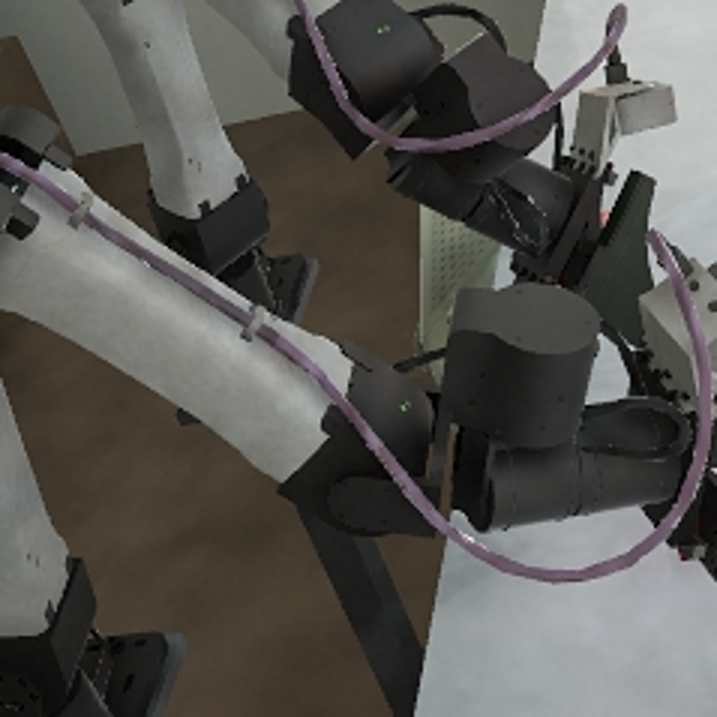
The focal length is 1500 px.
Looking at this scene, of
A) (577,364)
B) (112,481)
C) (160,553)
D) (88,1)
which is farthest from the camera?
(112,481)

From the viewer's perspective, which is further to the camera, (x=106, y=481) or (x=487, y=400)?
(x=106, y=481)

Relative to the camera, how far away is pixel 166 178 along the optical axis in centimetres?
118.5

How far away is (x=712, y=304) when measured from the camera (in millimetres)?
720

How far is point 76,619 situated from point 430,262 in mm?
691

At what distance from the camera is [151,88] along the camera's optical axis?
1.124 meters

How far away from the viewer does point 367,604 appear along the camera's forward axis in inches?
58.05

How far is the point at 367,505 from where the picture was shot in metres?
0.742

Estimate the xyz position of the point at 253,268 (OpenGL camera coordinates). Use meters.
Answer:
(-0.087, 0.075, -1.267)

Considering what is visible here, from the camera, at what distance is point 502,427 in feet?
2.356

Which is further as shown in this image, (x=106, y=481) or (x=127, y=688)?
(x=106, y=481)

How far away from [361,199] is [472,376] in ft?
6.790

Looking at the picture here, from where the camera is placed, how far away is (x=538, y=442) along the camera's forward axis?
2.359ft

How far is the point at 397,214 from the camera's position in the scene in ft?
8.771

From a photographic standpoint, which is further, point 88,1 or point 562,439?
point 88,1

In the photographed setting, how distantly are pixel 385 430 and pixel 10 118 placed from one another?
230 mm

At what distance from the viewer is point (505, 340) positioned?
0.692m

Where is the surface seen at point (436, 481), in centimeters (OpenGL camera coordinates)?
(3.8, -6.0, -73.2)

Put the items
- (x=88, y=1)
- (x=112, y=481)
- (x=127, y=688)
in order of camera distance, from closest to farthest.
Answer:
(x=127, y=688) < (x=88, y=1) < (x=112, y=481)

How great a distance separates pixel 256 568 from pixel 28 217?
139.1 centimetres

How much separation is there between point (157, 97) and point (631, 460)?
0.529 meters

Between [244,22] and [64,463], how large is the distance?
151.0cm

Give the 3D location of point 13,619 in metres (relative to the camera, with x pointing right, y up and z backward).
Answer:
(-0.191, -0.145, -0.840)
